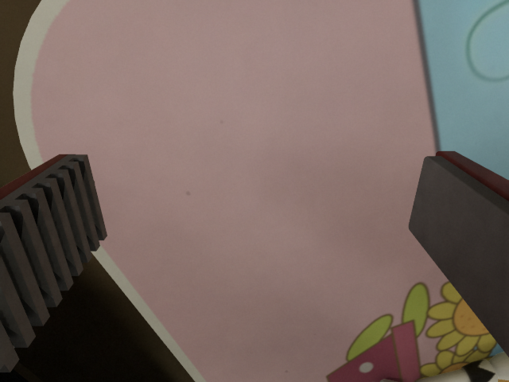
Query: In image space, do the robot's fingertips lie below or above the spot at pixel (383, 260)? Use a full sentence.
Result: In the photo, the robot's fingertips are above the spot at pixel (383, 260).
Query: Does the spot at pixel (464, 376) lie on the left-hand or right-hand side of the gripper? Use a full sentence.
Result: Compared with the jaws, the spot at pixel (464, 376) is off to the right.
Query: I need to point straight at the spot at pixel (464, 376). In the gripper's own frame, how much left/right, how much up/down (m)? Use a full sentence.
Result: To line the gripper up with the spot at pixel (464, 376) in its own frame, it should move 0.148 m right and 0.185 m down.
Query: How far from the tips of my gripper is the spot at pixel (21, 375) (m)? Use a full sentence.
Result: The spot at pixel (21, 375) sits 0.342 m from the gripper's fingertips.
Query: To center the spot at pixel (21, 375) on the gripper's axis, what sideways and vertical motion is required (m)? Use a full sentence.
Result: In the gripper's own frame, pointing the fingers straight at the spot at pixel (21, 375) calls for a shift of 0.207 m left and 0.242 m down.
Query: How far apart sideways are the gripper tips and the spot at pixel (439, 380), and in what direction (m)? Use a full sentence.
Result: The side-to-side move that centers the gripper on the spot at pixel (439, 380) is 0.131 m right.
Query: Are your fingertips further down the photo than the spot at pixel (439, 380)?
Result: No.
